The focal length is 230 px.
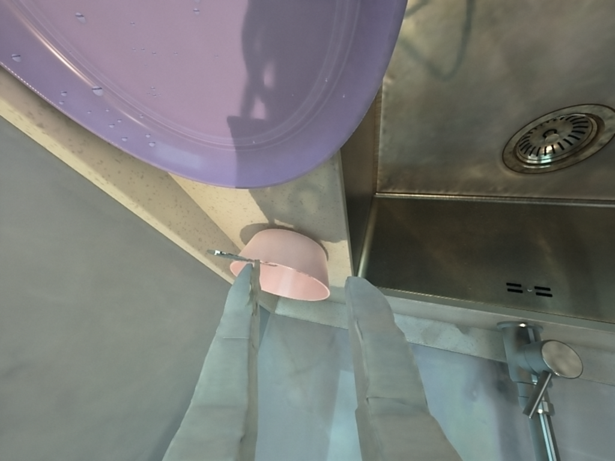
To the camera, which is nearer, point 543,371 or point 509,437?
point 543,371

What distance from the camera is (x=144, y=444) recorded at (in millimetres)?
238

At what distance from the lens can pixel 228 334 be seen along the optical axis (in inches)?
2.93

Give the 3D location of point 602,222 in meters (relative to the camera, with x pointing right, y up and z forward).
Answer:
(0.461, 0.012, 0.360)

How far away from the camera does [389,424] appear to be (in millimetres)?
56

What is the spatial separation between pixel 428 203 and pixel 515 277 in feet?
0.577

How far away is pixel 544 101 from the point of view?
0.910 ft

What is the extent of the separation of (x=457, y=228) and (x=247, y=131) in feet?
1.314

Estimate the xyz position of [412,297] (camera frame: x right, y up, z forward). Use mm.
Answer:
(166, -106, 363)

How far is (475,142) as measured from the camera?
338 millimetres

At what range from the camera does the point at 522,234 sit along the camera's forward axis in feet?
1.236

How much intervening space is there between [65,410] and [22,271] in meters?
0.113

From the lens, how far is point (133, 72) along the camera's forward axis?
0.133 metres

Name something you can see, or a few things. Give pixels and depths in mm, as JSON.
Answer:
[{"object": "sink drain strainer", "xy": [567, 134], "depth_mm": 321}, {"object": "faucet handle", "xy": [565, 359], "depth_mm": 268}]

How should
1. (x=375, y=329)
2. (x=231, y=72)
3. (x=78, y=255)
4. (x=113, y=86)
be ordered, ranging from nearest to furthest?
(x=375, y=329) < (x=231, y=72) < (x=113, y=86) < (x=78, y=255)

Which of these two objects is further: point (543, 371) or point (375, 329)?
point (543, 371)

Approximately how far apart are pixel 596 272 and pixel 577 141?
18.9cm

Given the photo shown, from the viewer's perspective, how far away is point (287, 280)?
32.0 cm
